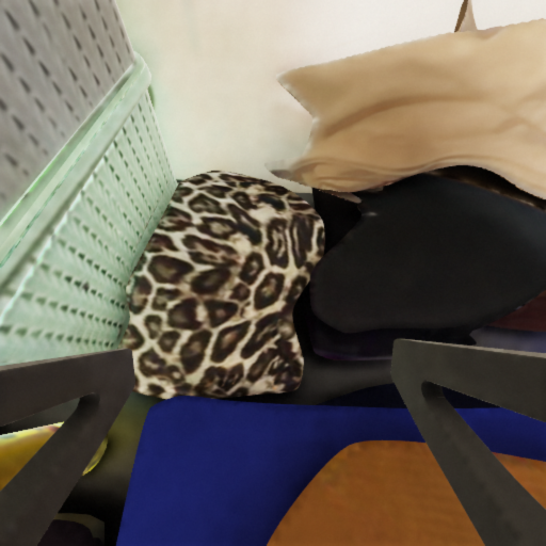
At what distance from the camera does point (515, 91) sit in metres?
0.124

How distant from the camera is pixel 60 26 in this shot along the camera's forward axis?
111 mm

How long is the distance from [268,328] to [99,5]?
235 mm

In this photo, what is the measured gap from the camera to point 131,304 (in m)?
0.178

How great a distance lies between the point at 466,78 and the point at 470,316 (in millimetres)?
147

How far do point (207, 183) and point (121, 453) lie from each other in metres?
0.261

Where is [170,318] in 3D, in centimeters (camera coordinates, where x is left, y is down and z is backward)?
(8.1, 3.6, -16.7)

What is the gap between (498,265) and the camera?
0.465 feet

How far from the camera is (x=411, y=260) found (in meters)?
0.149

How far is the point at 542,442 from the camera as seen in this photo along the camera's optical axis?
11.6 centimetres

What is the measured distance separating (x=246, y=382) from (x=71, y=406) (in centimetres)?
15.6

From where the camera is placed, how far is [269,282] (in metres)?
0.167

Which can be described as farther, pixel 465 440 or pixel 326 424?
pixel 326 424

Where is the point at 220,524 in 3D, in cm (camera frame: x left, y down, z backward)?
(2.8, 13.4, -11.3)

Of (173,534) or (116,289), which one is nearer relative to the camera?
(173,534)

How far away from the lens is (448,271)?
0.471 ft

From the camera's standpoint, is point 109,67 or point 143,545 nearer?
point 143,545

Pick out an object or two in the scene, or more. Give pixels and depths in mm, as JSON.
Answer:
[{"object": "leopard print fabric", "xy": [180, 332], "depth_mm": 164}, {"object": "tan crumpled cloth", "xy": [382, 94], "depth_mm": 146}]
